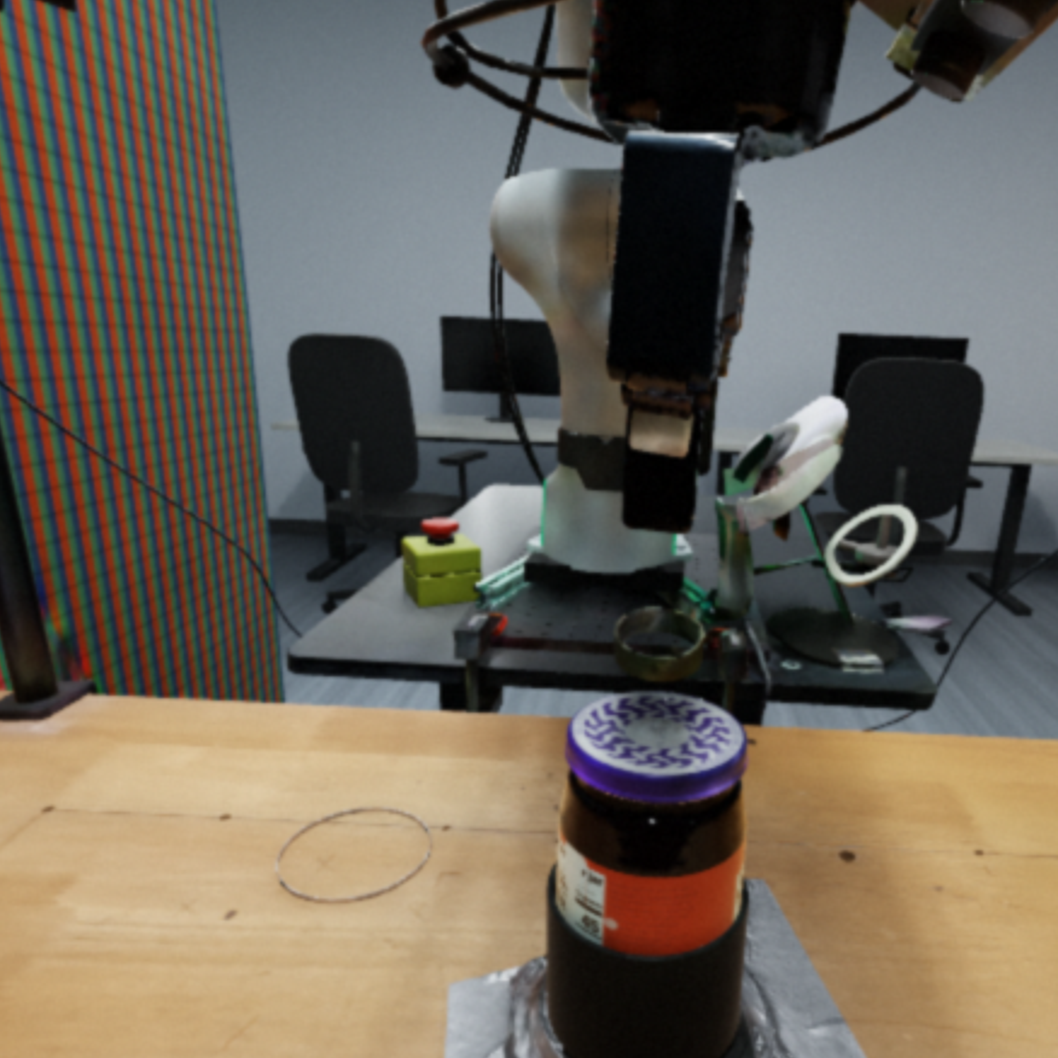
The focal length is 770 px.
how wide the tape roll at (670, 617) is?
3 inches
Give the depth of the white curved shell at (793, 448) relative to the camera.
27 inches
